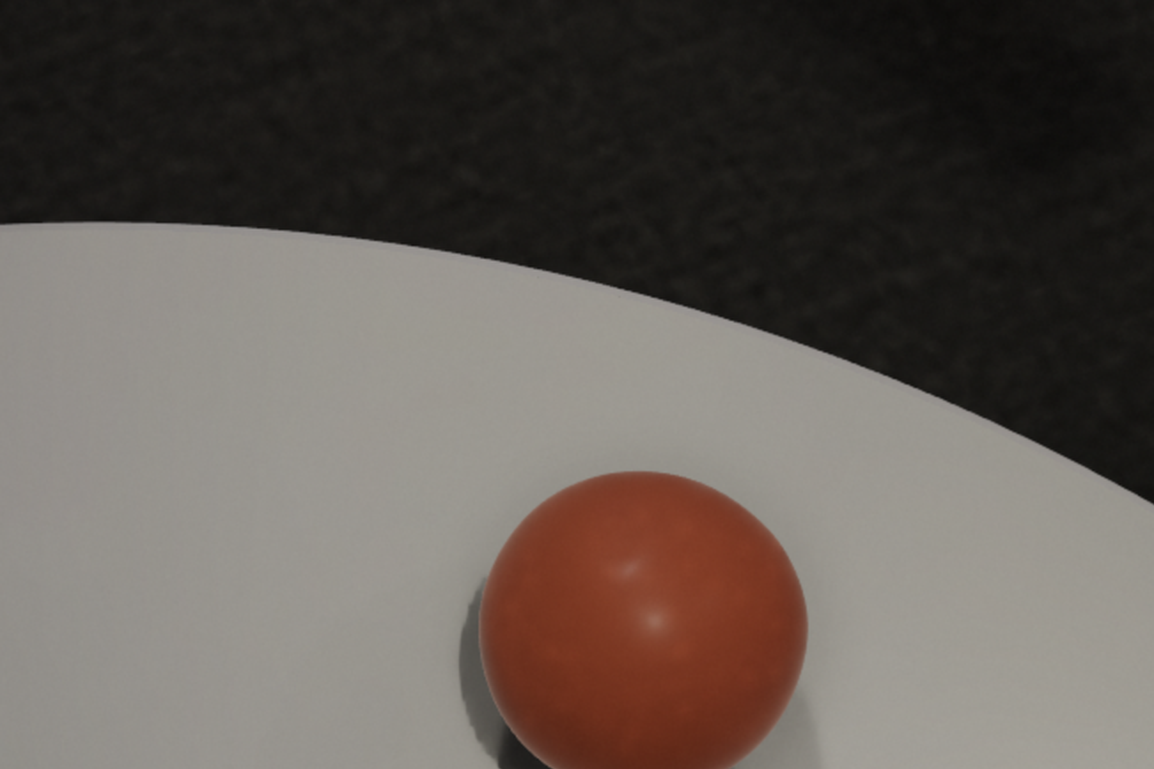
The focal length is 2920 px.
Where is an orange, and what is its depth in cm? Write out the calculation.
Location: (678, 668)
Opposite edges: (494, 560), (786, 706)
Size in the image = √((786 - 494)² + (706 - 560)²) = 326 px
Physical size ≈ 7.1 cm
Distance from the camera = focal length × physical size / size in the image = 2920 × 7.1 / 326 = 63.6 cm
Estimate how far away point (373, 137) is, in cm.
149.5
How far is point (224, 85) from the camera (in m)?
1.51
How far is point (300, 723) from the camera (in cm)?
69.0
